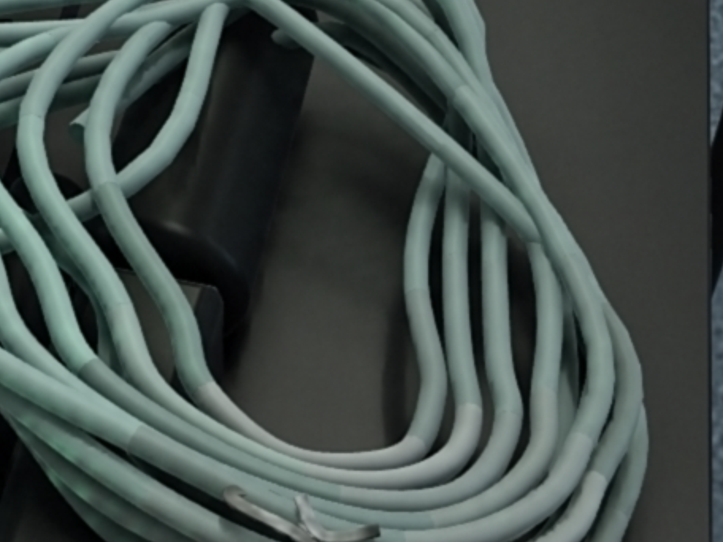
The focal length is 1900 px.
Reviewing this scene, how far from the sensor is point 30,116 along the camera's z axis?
0.364m

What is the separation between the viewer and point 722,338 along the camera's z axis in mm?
1458

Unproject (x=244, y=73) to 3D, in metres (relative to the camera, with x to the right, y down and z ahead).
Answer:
(-0.026, -0.043, 0.414)

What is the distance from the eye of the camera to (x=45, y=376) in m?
0.319

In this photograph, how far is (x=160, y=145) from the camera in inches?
14.51

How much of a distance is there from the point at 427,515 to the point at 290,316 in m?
0.105

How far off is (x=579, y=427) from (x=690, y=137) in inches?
5.36

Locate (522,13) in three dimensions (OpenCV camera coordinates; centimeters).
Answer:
(4.2, -6.7, 49.2)

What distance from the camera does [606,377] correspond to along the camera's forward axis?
0.360 m

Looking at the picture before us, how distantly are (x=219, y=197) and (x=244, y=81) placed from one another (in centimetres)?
3.5

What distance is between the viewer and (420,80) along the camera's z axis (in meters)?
0.420

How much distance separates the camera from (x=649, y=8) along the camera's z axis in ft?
1.627

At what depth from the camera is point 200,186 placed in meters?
0.389

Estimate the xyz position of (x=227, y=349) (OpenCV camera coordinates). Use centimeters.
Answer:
(-2.9, 1.7, 41.0)

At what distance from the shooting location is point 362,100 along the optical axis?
0.467 meters
